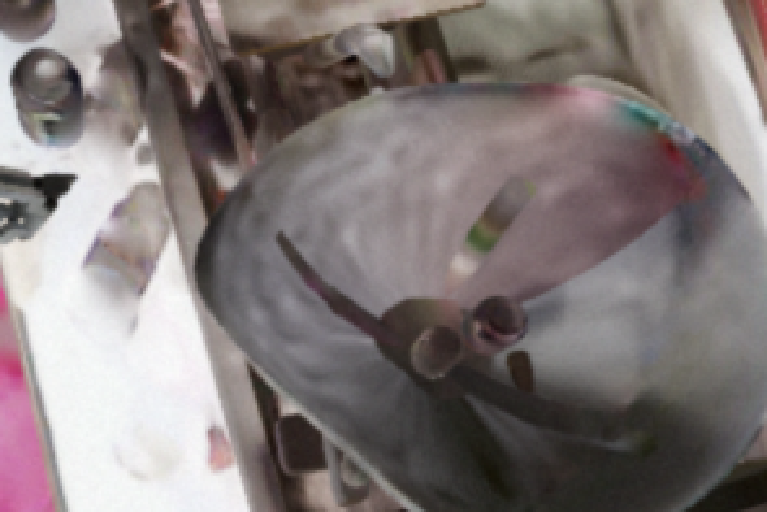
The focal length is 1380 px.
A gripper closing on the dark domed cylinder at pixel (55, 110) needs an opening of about 4.6 cm.
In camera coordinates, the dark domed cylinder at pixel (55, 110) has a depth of 92.7 cm.
